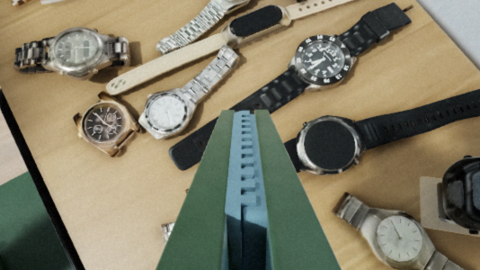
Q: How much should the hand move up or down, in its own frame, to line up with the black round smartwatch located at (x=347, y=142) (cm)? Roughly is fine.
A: down 5 cm
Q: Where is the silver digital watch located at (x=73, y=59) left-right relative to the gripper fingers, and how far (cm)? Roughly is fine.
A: left 13 cm
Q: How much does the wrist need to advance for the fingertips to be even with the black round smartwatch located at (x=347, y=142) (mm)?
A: about 135 mm
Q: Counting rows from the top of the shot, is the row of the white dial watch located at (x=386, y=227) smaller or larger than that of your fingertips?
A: larger
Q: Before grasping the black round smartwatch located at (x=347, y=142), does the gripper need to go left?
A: no
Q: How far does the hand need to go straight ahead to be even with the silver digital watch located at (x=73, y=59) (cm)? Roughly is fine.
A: about 17 cm
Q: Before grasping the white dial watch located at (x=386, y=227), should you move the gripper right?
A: yes
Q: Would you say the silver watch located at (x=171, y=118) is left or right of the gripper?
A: left
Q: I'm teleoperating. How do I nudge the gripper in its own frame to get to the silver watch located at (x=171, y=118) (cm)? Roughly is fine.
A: left 6 cm / down 4 cm / forward 15 cm
